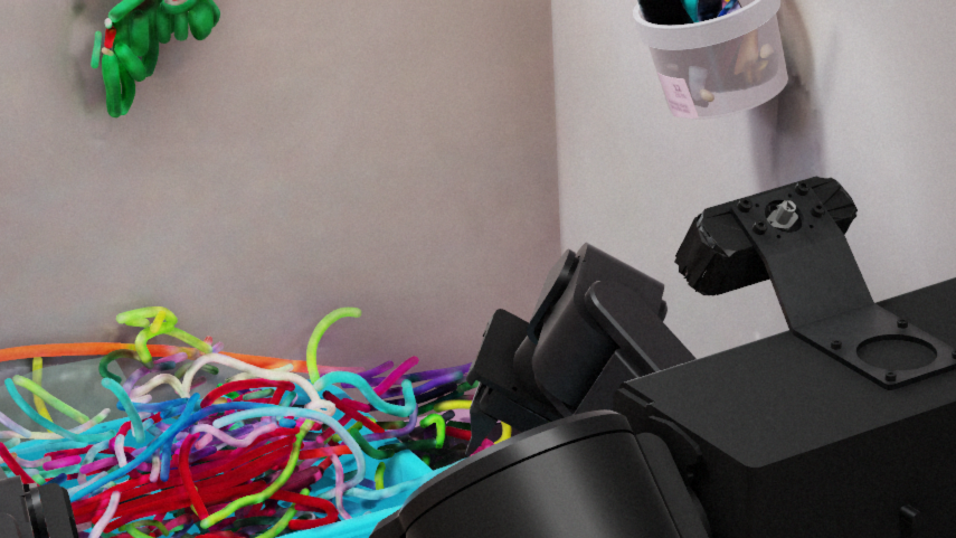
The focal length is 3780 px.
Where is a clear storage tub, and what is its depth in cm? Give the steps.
Location: (709, 63)
Opposite edges: (653, 61), (784, 58)
Span in the image = √((784 - 653)² + (61 - 58)²) = 131 px
Physical span ≈ 8.7 cm
Distance from the camera = focal length × physical span / span in the image = 3780 × 8.7 / 131 = 251.0 cm
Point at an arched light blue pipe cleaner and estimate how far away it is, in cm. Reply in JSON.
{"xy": [314, 414], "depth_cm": 262.2}
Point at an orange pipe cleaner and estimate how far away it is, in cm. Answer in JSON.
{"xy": [9, 356], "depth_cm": 271.7}
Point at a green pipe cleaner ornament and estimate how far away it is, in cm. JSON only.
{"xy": [147, 19], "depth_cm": 261.7}
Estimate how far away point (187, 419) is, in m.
2.653
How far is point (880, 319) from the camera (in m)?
1.905
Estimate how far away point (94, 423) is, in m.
2.692
